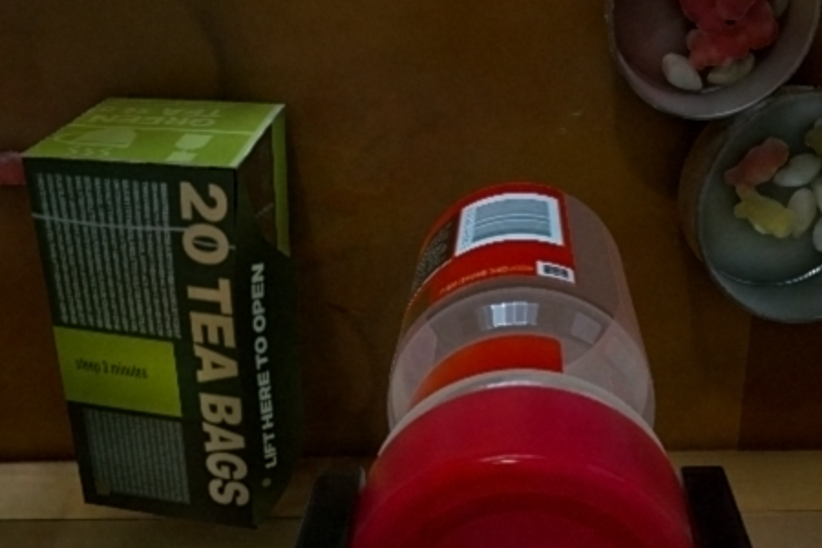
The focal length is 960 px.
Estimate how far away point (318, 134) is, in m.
0.377
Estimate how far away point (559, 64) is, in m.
0.363
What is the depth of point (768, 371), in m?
0.428
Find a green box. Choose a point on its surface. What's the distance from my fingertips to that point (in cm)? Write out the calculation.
Where the fingertips would meet: pixel (521, 505), depth ≈ 16.1 cm
Green box: pixel (192, 282), depth ≈ 31.2 cm
Ahead = object depth − fingertip depth = 31.2 − 16.1 = 15.1 cm
Right of the fingertips ≈ -10.6 cm
Down from the fingertips ≈ -5.6 cm
Total distance = √(ahead² + right² + down²) = √(15.1² + (-10.6)² + (-5.6)²) = 19.3 cm
